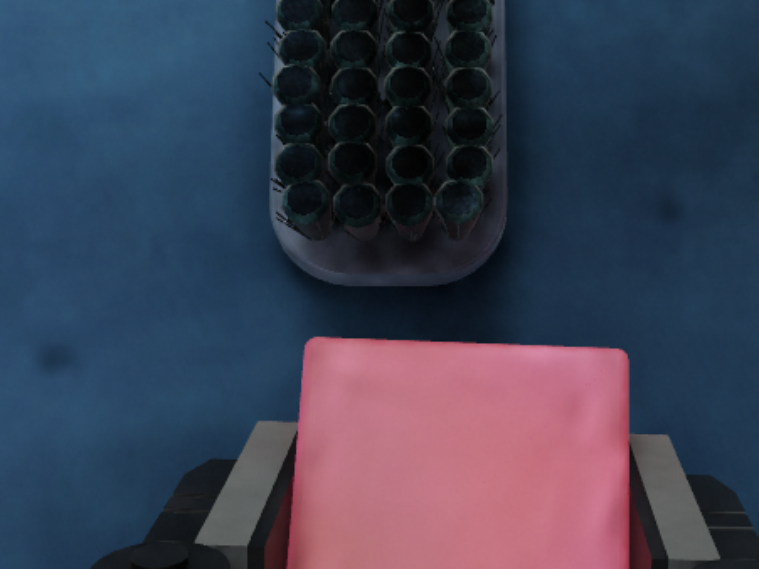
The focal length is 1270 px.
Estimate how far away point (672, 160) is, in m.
0.21
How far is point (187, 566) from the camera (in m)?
0.11
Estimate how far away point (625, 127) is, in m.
0.21
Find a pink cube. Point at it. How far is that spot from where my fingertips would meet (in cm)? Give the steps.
Where the fingertips would meet: at (461, 522), depth ~ 15.1 cm
Pink cube: at (478, 541), depth ~ 13.3 cm
Ahead = object depth - fingertip depth = 13.3 - 15.1 = -1.8 cm
Right of the fingertips ~ 0.3 cm
Down from the fingertips ~ -0.1 cm
Straight-line distance = sqrt(ahead**2 + right**2 + down**2) = sqrt((-1.8)**2 + 0.3**2 + (-0.1)**2) = 1.8 cm
